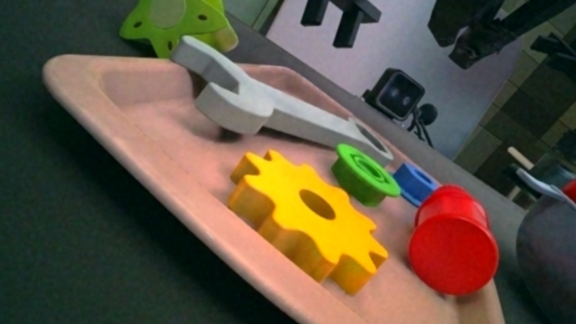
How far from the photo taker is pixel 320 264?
0.352ft

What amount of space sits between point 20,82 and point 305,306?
93 mm

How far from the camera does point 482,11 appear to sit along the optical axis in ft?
0.594

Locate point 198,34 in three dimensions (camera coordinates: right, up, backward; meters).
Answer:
(-0.036, 0.052, -0.175)

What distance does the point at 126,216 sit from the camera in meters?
0.095

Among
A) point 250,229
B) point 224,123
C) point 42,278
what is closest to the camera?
point 42,278

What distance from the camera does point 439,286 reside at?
0.154 meters

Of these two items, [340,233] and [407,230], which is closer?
[340,233]

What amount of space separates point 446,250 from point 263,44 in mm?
285

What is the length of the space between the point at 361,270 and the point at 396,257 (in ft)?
0.161

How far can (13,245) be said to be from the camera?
73 mm

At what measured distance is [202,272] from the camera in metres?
0.095

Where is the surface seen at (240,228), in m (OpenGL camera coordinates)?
(-0.010, -0.014, -0.092)

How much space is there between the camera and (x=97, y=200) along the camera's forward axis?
0.308ft

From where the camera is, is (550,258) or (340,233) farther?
(550,258)

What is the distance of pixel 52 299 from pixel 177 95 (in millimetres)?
99

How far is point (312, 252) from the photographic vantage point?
0.110 meters
